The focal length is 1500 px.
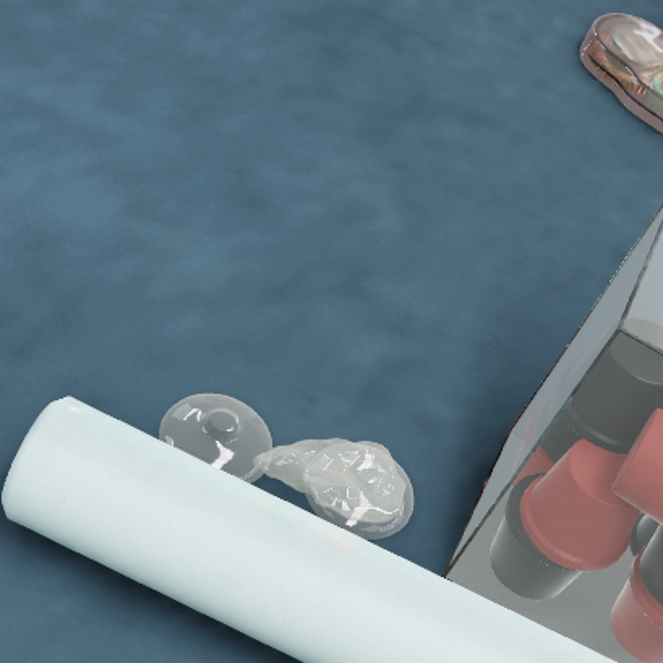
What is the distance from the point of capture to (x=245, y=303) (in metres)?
0.493

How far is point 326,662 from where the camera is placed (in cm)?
39.1

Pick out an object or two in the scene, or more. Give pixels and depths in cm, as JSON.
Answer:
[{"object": "correction tape", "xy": [616, 51], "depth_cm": 62.7}]

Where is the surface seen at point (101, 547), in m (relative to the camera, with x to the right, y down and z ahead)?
(-0.061, 0.057, 0.392)

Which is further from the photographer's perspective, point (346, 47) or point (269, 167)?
point (346, 47)

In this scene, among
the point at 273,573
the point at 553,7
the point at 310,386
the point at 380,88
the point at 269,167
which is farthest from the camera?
the point at 553,7

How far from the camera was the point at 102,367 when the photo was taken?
45.9 cm

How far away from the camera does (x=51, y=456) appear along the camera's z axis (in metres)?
0.389

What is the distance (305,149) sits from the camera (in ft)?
1.814

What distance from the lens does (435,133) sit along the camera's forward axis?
581 millimetres

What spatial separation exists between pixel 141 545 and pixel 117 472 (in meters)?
0.020

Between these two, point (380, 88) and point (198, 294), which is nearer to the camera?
point (198, 294)

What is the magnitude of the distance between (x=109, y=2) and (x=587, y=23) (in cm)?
21.4

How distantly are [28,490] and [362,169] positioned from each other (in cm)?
21.3

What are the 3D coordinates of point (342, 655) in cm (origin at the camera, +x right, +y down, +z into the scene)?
(0.3, 8.5, 38.8)

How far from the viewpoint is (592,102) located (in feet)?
2.049

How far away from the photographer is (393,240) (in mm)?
534

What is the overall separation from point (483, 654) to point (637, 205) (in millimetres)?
255
